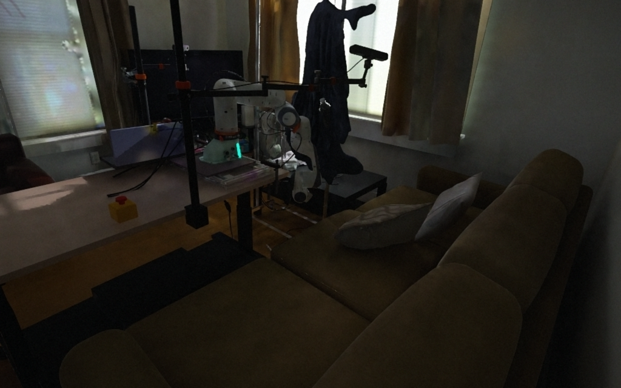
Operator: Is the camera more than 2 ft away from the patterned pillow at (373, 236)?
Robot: yes
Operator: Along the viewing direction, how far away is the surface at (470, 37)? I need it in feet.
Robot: Approximately 6.7 ft.
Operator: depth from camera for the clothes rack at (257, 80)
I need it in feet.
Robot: Looks like 7.5 ft.
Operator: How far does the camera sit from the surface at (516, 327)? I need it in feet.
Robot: 2.2 ft from the camera.
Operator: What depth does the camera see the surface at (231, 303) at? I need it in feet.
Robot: Roughly 3.9 ft.
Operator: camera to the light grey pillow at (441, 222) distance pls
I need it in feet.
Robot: It's about 5.0 ft away.
